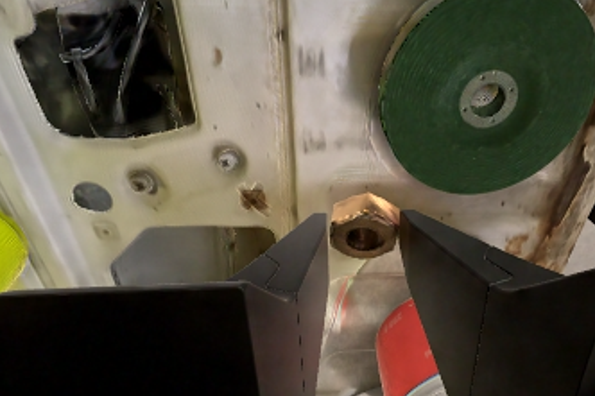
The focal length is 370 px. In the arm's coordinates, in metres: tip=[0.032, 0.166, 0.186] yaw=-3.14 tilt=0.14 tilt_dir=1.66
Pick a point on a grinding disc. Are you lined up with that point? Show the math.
Grinding disc: pixel (427, 4)
Spot straight below the gripper: (340, 124)
Gap right in the image ~ 0.035 m
Gap up in the image ~ 0.053 m
Image right, in the arm's axes = (cos(yaw), sin(yaw)) = (cos(-3.14), sin(-3.14)) = (-1.000, -0.002)
Image up, in the arm's axes = (-sin(yaw), cos(yaw)) = (0.002, -1.000)
Move = gap right * image right + gap up * image up = 0.035 * (-1.000, -0.002) + 0.053 * (0.002, -1.000) = (-0.035, -0.053) m
New position = tip + move = (0.032, 0.166) + (-0.035, -0.053) = (-0.003, 0.113) m
Length of the move = sqrt((-0.035)**2 + (-0.053)**2) = 0.064 m
Lined up (within 0.02 m)? 0.064 >= 0.02, so no
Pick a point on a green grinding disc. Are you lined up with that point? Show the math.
Green grinding disc: pixel (438, 90)
Spot straight below the gripper: (340, 124)
Gap right in the image ~ 0.043 m
Gap up in the image ~ 0.019 m
Image right, in the arm's axes = (cos(yaw), sin(yaw)) = (cos(-3.14), sin(-3.14)) = (-1.000, -0.002)
Image up, in the arm's axes = (-sin(yaw), cos(yaw)) = (0.002, -1.000)
Move = gap right * image right + gap up * image up = 0.043 * (-1.000, -0.002) + 0.019 * (0.002, -1.000) = (-0.043, -0.019) m
New position = tip + move = (0.032, 0.166) + (-0.043, -0.019) = (-0.011, 0.147) m
Length of the move = sqrt((-0.043)**2 + (-0.019)**2) = 0.047 m
Lined up (within 0.02 m)? 0.047 >= 0.02, so no
